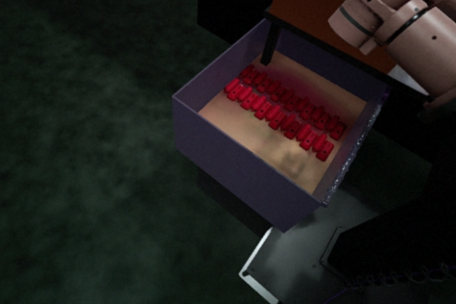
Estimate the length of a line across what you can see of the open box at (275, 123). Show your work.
Real size ≈ 56.4 cm
Opposite edges: (194, 76), (349, 166)
Size in pixels = sqrt((349 - 194)^2 + (166 - 76)^2) = 179 px
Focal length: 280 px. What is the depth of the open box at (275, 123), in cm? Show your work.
Distance from the camera = focal length * real size / size in pixels = 280 * 56.4 / 179 = 88.2 cm
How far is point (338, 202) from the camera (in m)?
1.154
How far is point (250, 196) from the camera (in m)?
1.004
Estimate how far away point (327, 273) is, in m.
1.007
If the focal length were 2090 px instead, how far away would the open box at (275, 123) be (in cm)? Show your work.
Distance from the camera = focal length * real size / size in pixels = 2090 * 56.4 / 179 = 658.5 cm
